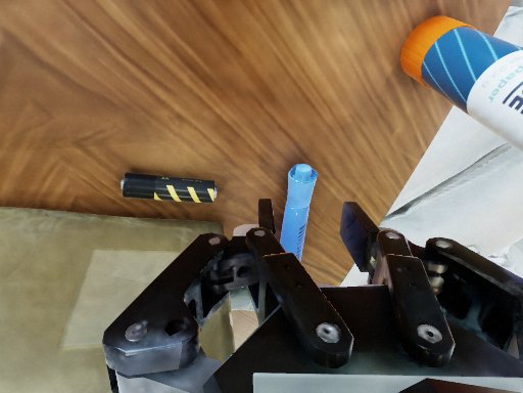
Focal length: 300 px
axial distance tip to pixel 121,193 = 9 millimetres
pixel 335,256 left or right of hand = right
tip-to-pixel 197,225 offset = left by 66 millimetres, down by 15 millimetres and forward by 16 millimetres
approach-axis distance from fingertips to pixel 335,256 = 59 millimetres
pixel 121,193 left/right of gripper = left
pixel 121,193 offset above or below gripper aim (wrist camera) = up by 11 millimetres
